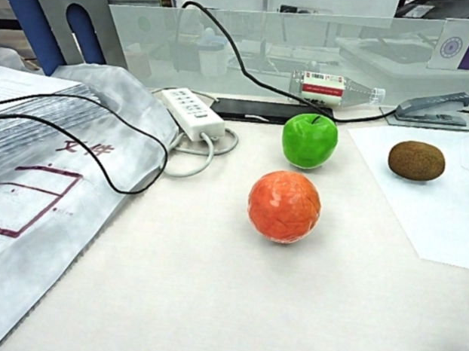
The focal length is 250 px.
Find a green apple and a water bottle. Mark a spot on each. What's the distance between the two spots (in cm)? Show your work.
Green apple: pixel (306, 150), depth ≈ 33.4 cm
Water bottle: pixel (333, 90), depth ≈ 50.8 cm
Offset in the image plane ≈ 17.2 cm
Depth offset = 50.8 - 33.4 = 17.4 cm
Distance = √(offset in the image plane² + depth offset²) = √(17.2² + 17.4²) = 24.5 cm
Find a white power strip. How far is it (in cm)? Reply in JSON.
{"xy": [198, 117], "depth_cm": 40.2}
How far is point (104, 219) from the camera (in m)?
0.282
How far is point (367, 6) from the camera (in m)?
0.564
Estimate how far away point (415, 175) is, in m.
0.341
